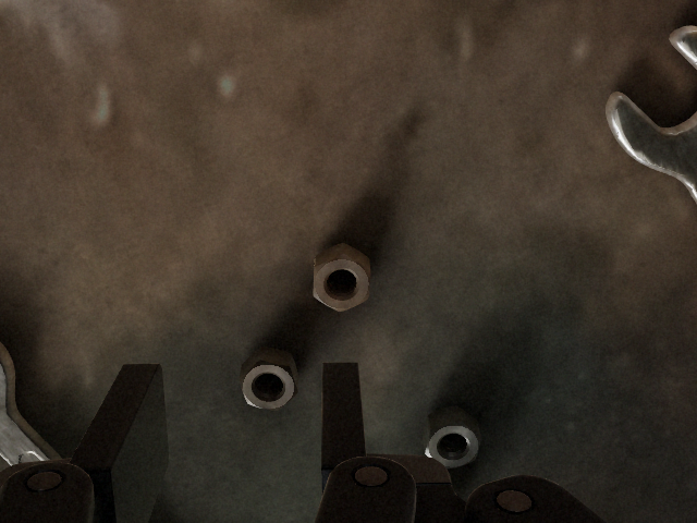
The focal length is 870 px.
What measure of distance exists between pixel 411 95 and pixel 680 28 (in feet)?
0.208

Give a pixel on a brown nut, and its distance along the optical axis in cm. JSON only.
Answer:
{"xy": [361, 269], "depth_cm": 21.8}

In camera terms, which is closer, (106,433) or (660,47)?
(106,433)

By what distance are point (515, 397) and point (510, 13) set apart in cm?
10.5

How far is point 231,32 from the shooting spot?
203 millimetres

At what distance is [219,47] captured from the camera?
0.205 metres

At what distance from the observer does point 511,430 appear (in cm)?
24.9

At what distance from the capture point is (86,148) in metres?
0.214

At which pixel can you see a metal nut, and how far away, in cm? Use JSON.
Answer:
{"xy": [436, 423], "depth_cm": 23.9}

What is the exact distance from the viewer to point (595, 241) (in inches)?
8.90

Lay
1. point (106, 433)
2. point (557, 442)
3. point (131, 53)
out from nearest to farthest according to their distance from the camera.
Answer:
point (106, 433)
point (131, 53)
point (557, 442)

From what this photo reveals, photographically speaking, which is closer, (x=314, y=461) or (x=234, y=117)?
(x=234, y=117)

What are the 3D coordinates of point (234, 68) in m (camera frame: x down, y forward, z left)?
(-0.046, 0.207, 0.027)

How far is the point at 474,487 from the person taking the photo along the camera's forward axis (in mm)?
256

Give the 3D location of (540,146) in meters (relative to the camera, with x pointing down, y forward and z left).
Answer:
(-0.028, 0.216, -0.048)

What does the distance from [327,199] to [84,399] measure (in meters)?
0.091

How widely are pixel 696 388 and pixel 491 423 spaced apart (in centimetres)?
5.7

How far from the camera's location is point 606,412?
0.809ft

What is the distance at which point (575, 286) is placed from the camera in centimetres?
23.1
